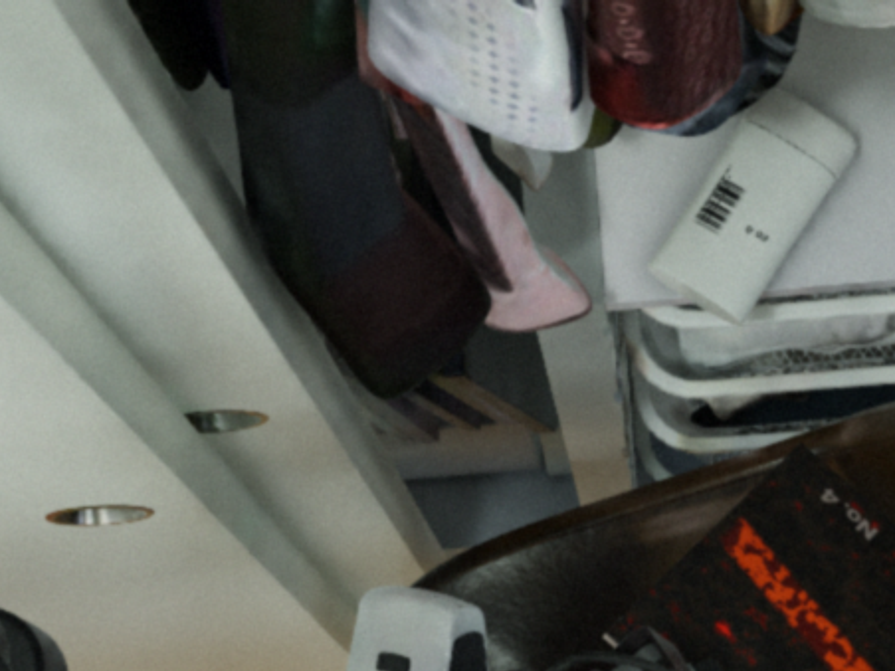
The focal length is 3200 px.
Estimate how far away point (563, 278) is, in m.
1.546
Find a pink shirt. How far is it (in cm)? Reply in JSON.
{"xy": [547, 297], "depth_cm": 154.9}
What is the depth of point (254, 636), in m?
2.162
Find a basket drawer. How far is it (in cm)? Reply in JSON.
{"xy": [660, 365], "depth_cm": 194.5}
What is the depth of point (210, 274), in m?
1.316
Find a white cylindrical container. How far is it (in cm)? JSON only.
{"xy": [767, 161], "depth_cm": 163.1}
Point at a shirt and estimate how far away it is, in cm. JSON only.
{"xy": [428, 309], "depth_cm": 148.7}
